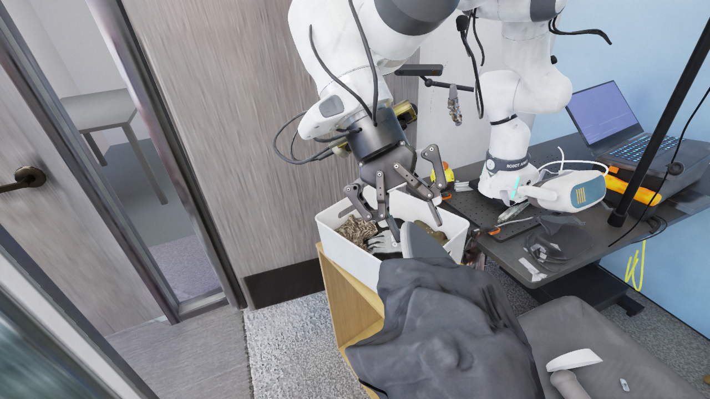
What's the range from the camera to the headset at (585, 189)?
It's roughly 79.9 cm from the lens.
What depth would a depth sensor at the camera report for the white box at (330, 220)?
The white box at (330, 220) sits about 104.3 cm away.
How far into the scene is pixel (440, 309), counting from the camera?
It's roughly 26.1 cm from the lens.
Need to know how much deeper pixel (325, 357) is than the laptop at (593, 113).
Pixel (325, 357) sits 31.3 cm further back.
